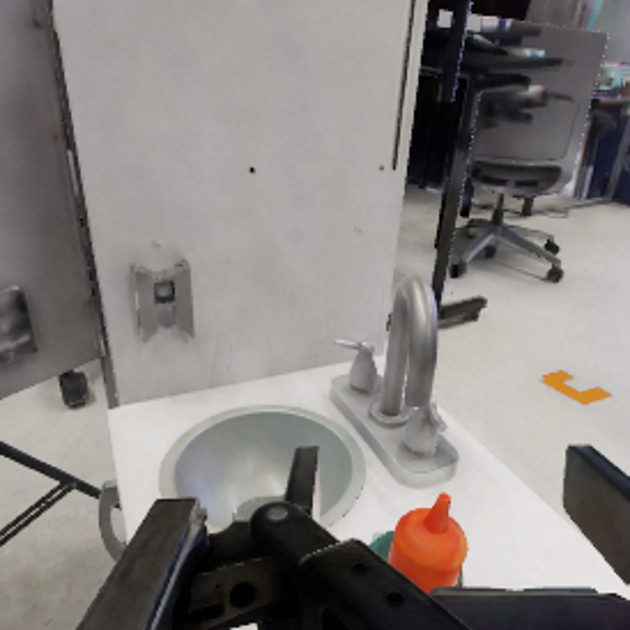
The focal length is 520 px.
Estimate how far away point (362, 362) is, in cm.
49.2
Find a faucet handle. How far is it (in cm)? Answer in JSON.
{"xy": [419, 440], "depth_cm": 41.7}
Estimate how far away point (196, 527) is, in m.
0.105
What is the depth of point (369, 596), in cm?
8.0
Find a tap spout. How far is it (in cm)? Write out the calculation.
Pixel: (419, 362)
Edge pixels: (406, 401), (421, 275)
Size in the image = sqrt((421 - 406)^2 + (401 - 275)^2) = 127 px
Actual size: about 9.0 cm
Distance from the camera = focal length * actual size / size in the image = 520 * 9.0 / 127 = 36.9 cm
